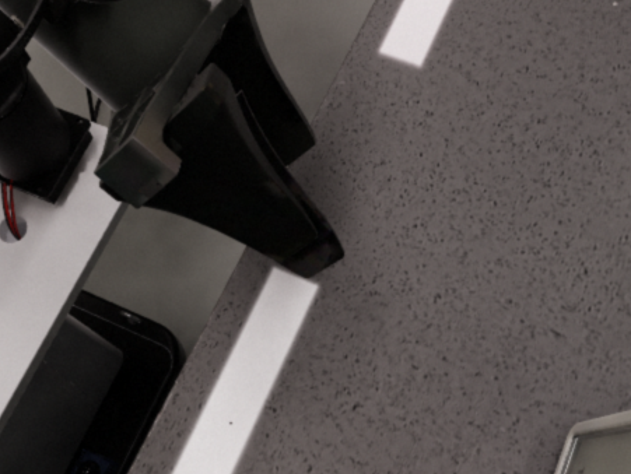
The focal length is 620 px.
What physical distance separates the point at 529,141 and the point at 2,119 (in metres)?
0.37

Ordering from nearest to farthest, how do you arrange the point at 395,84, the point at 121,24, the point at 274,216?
the point at 121,24 < the point at 274,216 < the point at 395,84

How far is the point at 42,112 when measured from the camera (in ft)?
1.57

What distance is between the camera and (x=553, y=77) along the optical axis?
1.538ft

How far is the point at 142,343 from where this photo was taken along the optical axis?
1.11m

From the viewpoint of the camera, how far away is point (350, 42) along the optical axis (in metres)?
1.52

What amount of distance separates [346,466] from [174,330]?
0.94 metres

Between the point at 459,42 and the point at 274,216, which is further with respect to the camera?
the point at 459,42

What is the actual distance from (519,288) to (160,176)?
285 mm

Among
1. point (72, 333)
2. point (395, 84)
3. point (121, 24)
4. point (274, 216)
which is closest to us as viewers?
point (121, 24)

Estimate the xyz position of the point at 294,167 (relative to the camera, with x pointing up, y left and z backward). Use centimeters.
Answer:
(4.8, 1.5, -44.2)

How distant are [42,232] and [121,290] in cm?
79.3

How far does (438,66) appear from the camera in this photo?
473 millimetres

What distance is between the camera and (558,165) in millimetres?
442

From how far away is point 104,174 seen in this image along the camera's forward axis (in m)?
0.19

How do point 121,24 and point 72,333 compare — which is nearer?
point 121,24

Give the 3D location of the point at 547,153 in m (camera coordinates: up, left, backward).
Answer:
(0.056, -0.159, -0.446)

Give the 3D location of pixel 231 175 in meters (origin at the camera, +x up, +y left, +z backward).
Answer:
(0.021, 0.030, -0.223)

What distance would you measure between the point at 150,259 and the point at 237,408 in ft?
3.24

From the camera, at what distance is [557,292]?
40.7 cm

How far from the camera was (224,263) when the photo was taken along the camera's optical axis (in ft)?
4.31

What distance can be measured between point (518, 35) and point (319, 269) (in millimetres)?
306
